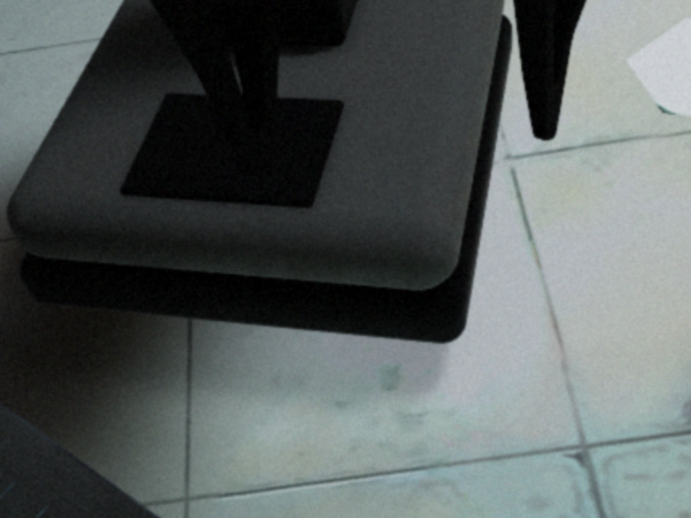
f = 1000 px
please estimate depth for the point at (286, 34)
Measure in m.
Answer:
1.100
please estimate depth for the point at (118, 296)
Measure in m.
Answer:
1.051
please estimate depth for the point at (552, 128)
Measure in m.
Answer:
0.279
please estimate depth for the point at (188, 199)
Measure in m.
Answer:
0.974
please estimate depth for the point at (186, 268)
Measure in m.
Answer:
1.005
please estimate depth for the point at (183, 96)
Measure in m.
Answer:
1.069
How far is the point at (331, 112) from me, looking through this camera, in m?
Answer:
1.021
Please compute the straight-line distance between the point at (286, 34) and the point at (188, 199). Measure in m.
Answer:
0.244
